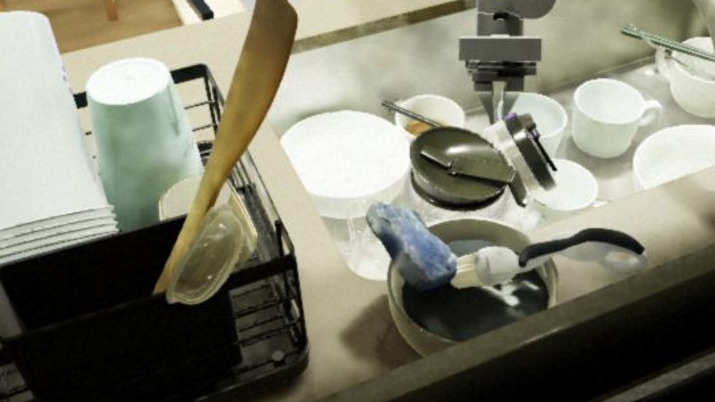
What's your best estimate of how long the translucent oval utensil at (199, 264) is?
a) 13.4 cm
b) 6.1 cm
b)
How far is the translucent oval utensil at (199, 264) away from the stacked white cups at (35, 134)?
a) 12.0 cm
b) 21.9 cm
b)
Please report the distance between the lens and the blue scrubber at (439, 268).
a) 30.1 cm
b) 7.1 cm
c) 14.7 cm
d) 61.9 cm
d)
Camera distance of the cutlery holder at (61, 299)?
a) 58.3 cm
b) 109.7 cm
a)
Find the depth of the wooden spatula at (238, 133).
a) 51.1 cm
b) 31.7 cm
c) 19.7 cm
a)
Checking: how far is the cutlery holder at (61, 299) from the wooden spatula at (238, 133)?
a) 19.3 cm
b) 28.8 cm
a)
